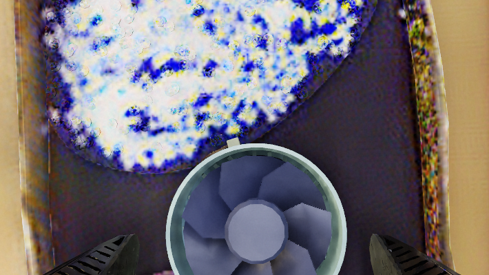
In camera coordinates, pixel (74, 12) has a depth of 16.3 centimeters.
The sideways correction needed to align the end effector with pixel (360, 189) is 4.3 centimeters to the right.
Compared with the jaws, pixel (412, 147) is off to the right.
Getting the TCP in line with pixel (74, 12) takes 7.5 centimeters to the left and 6.7 centimeters up.
